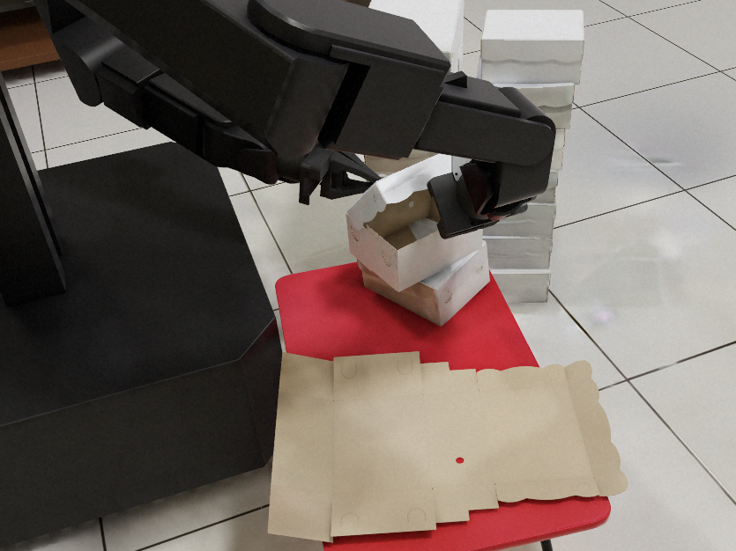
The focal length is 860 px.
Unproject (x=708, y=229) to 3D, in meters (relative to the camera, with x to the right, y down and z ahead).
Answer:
(0.645, -0.088, 1.626)

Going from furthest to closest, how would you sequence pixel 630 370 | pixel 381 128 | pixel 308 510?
pixel 630 370
pixel 308 510
pixel 381 128

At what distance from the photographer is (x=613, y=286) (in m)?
1.516

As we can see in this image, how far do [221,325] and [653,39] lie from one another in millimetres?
1662

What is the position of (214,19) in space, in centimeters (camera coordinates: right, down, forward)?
(-11.5, -19.2, 64.8)

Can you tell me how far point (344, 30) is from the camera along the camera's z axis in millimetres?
658

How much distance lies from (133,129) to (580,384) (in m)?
1.438

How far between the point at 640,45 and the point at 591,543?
5.139 ft

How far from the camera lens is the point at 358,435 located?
1.004 meters

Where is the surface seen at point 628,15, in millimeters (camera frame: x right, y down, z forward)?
(742, -740, 2436)

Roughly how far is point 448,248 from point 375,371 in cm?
18.2

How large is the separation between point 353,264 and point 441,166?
10.42 inches

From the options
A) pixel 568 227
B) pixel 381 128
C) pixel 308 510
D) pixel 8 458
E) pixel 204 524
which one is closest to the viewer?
pixel 381 128

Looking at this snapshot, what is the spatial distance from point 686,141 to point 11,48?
1.769 metres

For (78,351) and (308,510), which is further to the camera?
(78,351)

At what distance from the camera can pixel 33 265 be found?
3.864 feet

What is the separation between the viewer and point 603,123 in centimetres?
196.6

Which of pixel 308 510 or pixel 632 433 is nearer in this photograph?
pixel 308 510

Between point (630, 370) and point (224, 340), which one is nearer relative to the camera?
point (224, 340)

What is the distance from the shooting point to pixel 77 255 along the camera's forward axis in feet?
4.225

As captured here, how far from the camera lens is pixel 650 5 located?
8.135 feet

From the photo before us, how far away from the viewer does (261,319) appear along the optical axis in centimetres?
114.4

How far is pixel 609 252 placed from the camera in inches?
62.72
